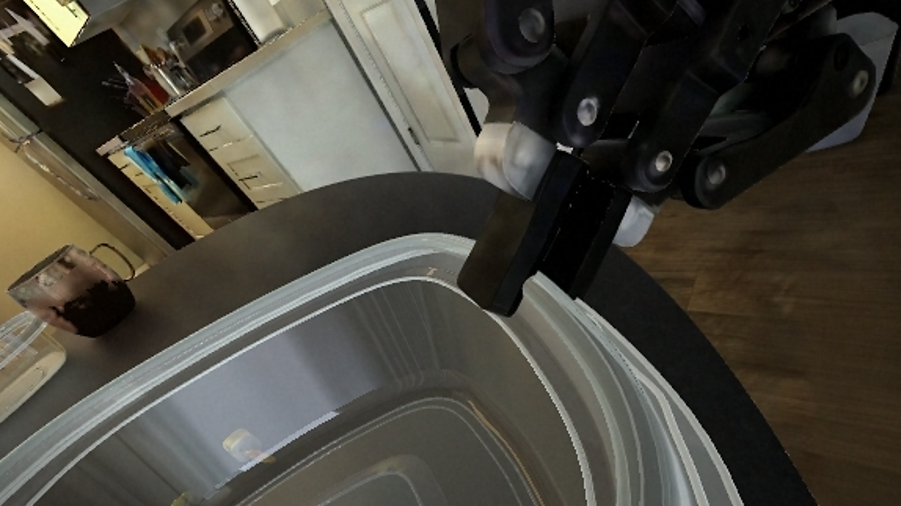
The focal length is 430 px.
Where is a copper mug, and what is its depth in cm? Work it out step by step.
Position in the image: (69, 288)
Endpoints: (47, 256), (116, 325)
Apparent size = √((116 - 47)² + (325 - 256)²) = 98 px
Real size ≈ 12.8 cm
Distance from the camera = focal length × real size / apparent size = 430 × 12.8 / 98 = 56.2 cm
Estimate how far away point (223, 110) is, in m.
1.605
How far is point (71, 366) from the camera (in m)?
0.531
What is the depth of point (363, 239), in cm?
41.2
